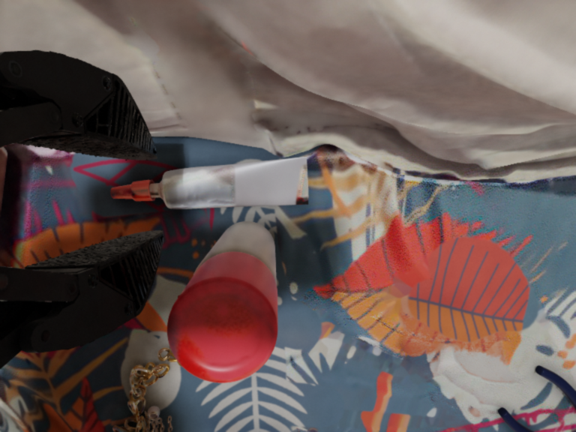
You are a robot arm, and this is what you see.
Ranking pixel (x=470, y=32) and the glue tube located at (x=233, y=192) by depth, the farther comes out as the glue tube located at (x=233, y=192).
Between the pliers located at (x=567, y=388) and pixel (x=337, y=43), the one closer to the camera is pixel (x=337, y=43).
Looking through the camera, pixel (x=402, y=252) is about 10 inches away.
From where the picture was taken, pixel (x=13, y=333) is about 4 inches away.
As far as I can tell, pixel (x=429, y=330) is 11 inches from the camera.
The camera sees pixel (x=410, y=218) at a depth of 10 inches.
Relative to the camera, pixel (x=331, y=185) sits at a depth of 10 inches.
The pliers located at (x=567, y=388) lie at a distance from the glue tube located at (x=233, y=192) of about 11 inches.
